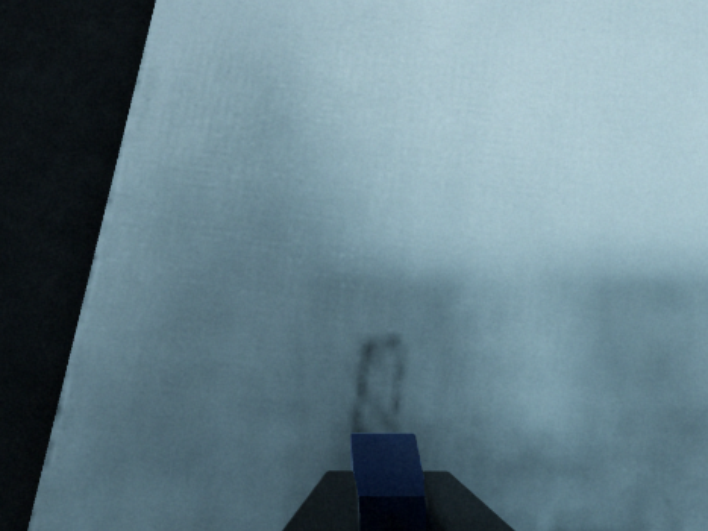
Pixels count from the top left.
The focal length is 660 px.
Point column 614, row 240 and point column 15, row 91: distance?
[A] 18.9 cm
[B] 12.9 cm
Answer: B
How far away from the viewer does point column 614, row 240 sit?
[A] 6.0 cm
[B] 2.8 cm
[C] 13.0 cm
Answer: C
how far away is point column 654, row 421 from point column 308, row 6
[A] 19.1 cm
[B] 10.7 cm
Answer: B
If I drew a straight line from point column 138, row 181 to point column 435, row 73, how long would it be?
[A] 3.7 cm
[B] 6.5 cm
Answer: B
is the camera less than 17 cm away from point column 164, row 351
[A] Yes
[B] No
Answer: A
